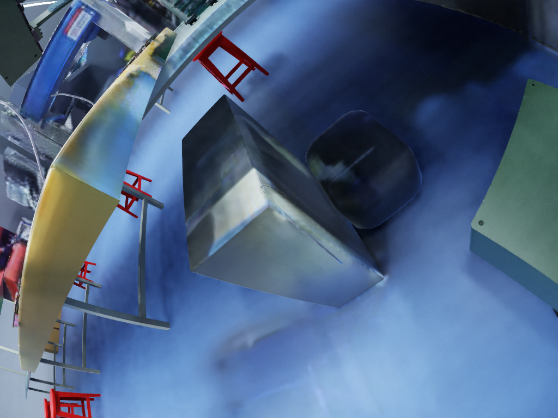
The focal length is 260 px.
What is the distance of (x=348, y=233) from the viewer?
74.3 centimetres

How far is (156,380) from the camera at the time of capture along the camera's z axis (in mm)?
1264

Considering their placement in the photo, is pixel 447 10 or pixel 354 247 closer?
pixel 354 247

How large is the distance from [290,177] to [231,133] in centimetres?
16.9

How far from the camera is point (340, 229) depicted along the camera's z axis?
672 millimetres

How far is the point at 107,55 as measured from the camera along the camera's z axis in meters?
0.71

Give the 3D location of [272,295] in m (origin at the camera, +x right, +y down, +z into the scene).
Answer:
(-0.026, 0.355, 1.021)

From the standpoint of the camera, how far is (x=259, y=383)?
871 millimetres

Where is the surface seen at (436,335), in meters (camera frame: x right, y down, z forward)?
(0.454, 0.366, 0.594)

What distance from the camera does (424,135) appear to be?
87.0 centimetres

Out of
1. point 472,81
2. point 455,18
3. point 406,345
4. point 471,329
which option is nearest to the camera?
point 471,329

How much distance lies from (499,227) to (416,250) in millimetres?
349

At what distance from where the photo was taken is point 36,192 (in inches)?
27.46

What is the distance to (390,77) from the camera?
108.8 centimetres

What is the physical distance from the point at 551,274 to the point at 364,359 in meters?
0.59

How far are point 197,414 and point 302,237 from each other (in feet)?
3.94

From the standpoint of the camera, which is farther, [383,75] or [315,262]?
[383,75]
